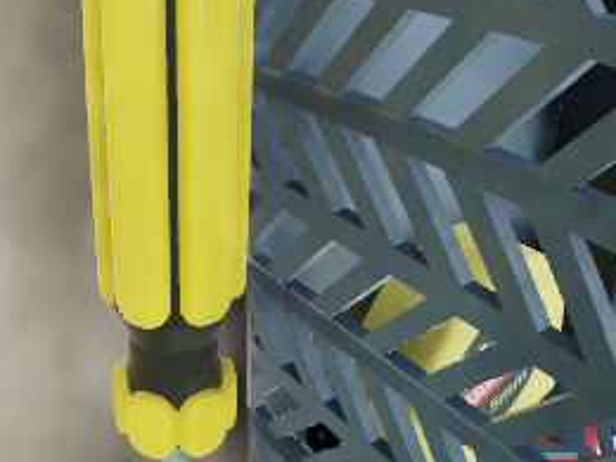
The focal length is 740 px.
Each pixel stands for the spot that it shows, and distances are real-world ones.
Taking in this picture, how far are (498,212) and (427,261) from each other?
0.013 m

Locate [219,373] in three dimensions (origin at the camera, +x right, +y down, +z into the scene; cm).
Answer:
(-1.0, 1.7, 8.7)

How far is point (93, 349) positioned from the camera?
0.118m

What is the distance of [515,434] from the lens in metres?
0.084

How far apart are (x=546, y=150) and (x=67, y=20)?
132 mm

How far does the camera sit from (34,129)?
0.097 metres

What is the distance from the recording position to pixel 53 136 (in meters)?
0.099

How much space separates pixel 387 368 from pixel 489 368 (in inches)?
0.81

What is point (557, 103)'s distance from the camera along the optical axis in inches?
7.15

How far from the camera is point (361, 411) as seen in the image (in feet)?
0.361

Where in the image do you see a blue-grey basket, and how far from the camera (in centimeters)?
(430, 79), 8.0 centimeters

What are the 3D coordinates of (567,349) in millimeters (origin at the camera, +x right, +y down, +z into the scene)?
(28, 12, 75)

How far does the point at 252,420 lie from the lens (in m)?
0.142

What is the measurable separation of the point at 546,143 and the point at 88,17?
144mm

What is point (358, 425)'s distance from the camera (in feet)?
0.361
